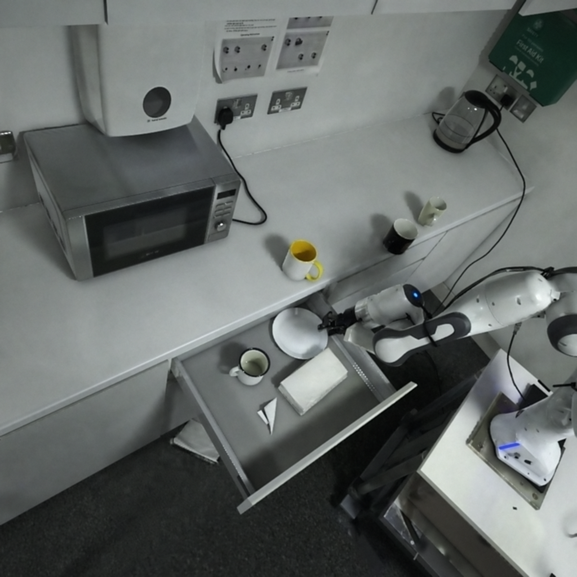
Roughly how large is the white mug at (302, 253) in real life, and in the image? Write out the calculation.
Physical size ≈ 11.7 cm
Edge pixels: (301, 279), (303, 240)
Size in the image = √((303 − 301)² + (279 − 240)²) = 39 px
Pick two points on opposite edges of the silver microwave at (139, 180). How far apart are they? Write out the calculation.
Physical size ≈ 46.3 cm
Edge pixels: (44, 209), (224, 155)
Size in the image = √((224 − 44)² + (209 − 155)²) = 188 px
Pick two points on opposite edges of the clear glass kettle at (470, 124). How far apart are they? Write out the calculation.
Physical size ≈ 19.7 cm
Edge pixels: (450, 108), (486, 136)
Size in the image = √((486 − 450)² + (136 − 108)²) = 46 px
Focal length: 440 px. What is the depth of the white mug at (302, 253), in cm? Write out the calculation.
Depth = focal length × physical size / size in the image = 440 × 11.7 / 39 = 132.0 cm
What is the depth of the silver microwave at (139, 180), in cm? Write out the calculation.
Depth = focal length × physical size / size in the image = 440 × 46.3 / 188 = 108.4 cm
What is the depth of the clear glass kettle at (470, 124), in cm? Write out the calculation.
Depth = focal length × physical size / size in the image = 440 × 19.7 / 46 = 188.4 cm
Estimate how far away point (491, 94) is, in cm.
201.1
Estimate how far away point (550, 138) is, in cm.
188.2
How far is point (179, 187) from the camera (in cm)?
105.8
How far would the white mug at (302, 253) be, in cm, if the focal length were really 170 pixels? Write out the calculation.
Depth = focal length × physical size / size in the image = 170 × 11.7 / 39 = 51.0 cm
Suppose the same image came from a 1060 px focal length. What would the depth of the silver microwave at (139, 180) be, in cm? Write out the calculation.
Depth = focal length × physical size / size in the image = 1060 × 46.3 / 188 = 261.1 cm
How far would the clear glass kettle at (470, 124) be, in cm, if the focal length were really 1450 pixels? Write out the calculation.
Depth = focal length × physical size / size in the image = 1450 × 19.7 / 46 = 621.0 cm
